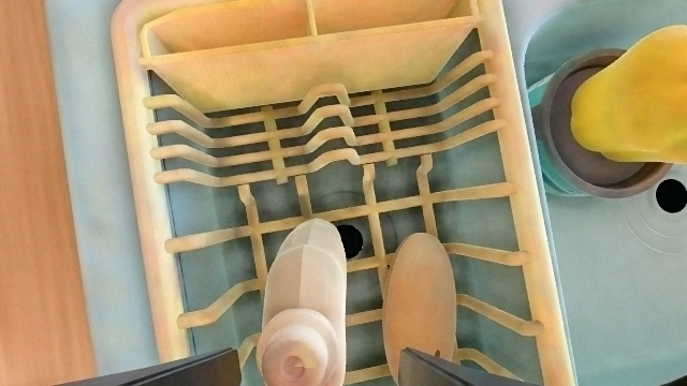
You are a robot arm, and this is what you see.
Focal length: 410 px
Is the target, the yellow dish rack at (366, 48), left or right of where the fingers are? Right, that's it.
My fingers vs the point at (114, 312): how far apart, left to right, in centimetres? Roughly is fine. Looks like 7 cm to the left.
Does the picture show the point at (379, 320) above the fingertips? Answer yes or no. Yes.
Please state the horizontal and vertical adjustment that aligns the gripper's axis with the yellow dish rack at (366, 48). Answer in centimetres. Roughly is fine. The gripper should go 1 cm to the right and 7 cm up.
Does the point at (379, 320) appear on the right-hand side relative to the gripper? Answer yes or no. Yes.
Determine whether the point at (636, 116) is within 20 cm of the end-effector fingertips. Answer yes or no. Yes.
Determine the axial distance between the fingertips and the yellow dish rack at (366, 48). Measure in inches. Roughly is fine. About 3 in along the axis.
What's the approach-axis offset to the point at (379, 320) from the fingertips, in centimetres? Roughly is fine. 7 cm more.
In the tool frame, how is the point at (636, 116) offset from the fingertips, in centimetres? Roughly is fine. Using the gripper's own axes, the move from the fingertips to the point at (636, 116) is 10 cm to the right, 5 cm up and 6 cm forward.
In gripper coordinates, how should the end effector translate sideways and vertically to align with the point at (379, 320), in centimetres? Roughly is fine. The alignment correction needed for the point at (379, 320) in the gripper frame is 2 cm to the right and 5 cm down.
